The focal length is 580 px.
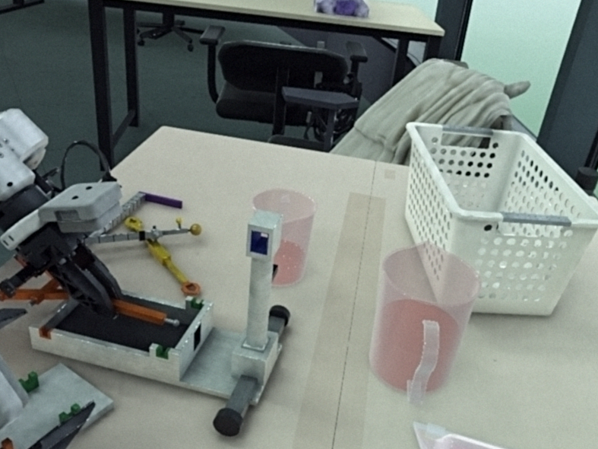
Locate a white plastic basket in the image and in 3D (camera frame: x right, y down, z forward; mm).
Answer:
[507, 294], at (244, 82, 662)

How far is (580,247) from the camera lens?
0.624 m

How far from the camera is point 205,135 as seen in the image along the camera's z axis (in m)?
1.064

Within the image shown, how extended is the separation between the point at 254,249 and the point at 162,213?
0.361 metres

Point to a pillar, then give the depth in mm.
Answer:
(261, 281), 502 mm

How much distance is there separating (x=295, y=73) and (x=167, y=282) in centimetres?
151.6

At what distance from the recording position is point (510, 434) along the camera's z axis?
52.7 cm

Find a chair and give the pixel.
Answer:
(295, 95)

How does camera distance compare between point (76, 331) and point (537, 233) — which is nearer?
point (76, 331)

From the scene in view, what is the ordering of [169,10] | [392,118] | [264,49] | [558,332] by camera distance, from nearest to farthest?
[558,332]
[392,118]
[264,49]
[169,10]

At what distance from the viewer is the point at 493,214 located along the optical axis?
592mm

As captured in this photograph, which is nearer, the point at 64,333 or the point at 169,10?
the point at 64,333

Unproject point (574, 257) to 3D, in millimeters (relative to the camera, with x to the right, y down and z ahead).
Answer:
(311, 37, 632)

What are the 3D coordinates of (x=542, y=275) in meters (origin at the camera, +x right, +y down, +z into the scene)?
(0.279, 0.057, 0.646)

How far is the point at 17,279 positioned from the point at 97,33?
6.578 feet

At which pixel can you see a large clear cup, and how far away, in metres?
(431, 298), 0.599 metres

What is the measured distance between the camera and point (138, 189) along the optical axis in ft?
2.834

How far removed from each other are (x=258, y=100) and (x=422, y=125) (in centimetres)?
144.7

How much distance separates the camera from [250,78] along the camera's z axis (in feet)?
6.938

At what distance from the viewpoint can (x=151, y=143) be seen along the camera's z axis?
101.1 cm

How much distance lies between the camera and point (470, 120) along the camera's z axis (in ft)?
4.285
